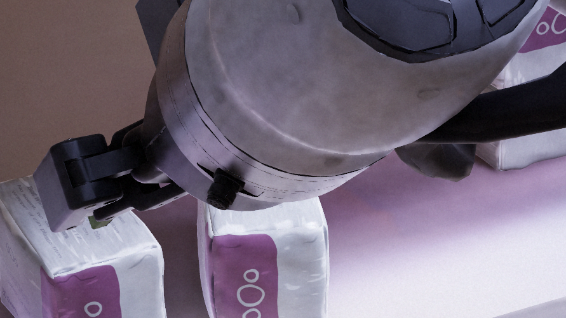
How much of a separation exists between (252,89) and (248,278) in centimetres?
38.5

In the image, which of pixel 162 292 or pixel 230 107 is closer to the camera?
pixel 230 107

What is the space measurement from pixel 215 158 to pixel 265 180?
19mm

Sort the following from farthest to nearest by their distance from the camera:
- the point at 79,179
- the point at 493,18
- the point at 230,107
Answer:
the point at 79,179 → the point at 230,107 → the point at 493,18

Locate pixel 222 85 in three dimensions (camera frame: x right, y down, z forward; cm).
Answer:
(-2.0, -2.4, 57.9)

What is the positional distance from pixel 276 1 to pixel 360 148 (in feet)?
0.22

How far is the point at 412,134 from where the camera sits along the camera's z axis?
54.6cm

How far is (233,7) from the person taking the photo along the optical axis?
535 mm

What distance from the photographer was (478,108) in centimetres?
55.6

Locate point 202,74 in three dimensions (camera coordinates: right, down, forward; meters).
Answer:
(-0.026, -0.027, 0.589)

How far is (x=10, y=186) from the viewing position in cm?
95.2

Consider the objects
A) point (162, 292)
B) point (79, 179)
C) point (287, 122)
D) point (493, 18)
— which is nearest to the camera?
point (493, 18)

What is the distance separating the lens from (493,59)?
0.50m

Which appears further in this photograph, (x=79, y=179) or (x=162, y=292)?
(x=162, y=292)

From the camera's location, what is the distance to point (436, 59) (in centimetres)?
49.7

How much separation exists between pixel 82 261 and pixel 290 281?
110 millimetres

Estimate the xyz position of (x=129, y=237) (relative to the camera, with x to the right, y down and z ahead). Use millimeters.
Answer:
(-77, 39, 907)

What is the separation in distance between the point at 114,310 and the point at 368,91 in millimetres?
422

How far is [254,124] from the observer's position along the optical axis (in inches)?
22.80

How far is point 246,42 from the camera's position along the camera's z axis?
53.2cm

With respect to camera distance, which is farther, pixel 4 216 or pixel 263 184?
pixel 4 216

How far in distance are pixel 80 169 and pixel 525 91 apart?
219 mm

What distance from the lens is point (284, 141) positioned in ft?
1.90
